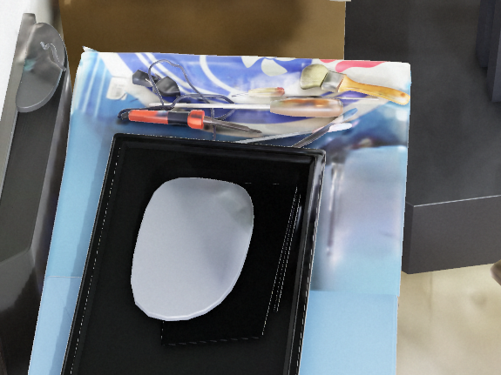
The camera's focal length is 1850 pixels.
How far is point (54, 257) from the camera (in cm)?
279.4
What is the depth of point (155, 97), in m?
2.997
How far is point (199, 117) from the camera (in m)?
2.928
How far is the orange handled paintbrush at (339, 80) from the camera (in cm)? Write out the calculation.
Real span ≈ 15.9 cm
Opposite edges: (301, 75), (398, 89)
Span in the image = √((398 − 301)² + (89 − 75)²) = 98 px
Depth = focal length × real span / span in the image = 1850 × 15.9 / 98 = 300.2 cm
